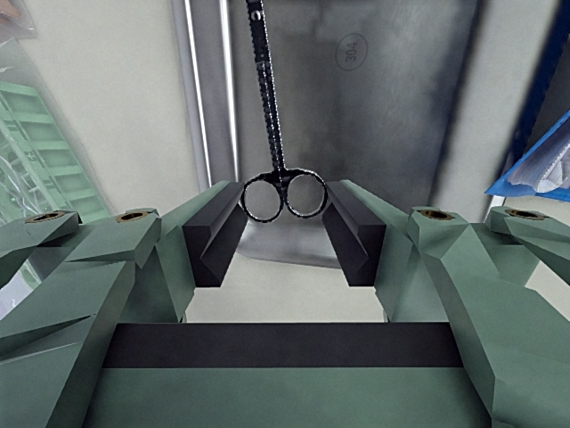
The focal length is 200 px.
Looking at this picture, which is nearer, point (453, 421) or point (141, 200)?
point (453, 421)

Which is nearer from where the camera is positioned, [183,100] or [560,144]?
[560,144]

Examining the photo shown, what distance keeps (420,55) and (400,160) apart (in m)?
0.064

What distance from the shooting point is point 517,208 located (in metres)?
0.141

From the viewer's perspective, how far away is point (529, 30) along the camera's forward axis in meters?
0.099

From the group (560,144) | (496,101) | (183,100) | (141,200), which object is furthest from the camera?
(141,200)

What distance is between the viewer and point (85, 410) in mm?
16

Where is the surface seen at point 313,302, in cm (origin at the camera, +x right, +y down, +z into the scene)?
(3.0, 9.2, 20.4)

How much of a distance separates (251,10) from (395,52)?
4.11 inches

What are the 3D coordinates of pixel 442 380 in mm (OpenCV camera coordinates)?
(15, 16, 19)

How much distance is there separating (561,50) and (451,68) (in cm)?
4.3

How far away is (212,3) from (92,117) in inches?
6.06

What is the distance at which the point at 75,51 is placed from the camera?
16.9 centimetres

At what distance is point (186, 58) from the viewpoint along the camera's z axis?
130 millimetres

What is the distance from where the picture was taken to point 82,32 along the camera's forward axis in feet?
0.533

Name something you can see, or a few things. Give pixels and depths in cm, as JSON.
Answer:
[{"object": "scissors", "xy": [284, 179], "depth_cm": 9.3}]

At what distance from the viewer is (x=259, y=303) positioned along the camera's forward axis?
0.220m

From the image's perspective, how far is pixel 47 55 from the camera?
0.575 feet
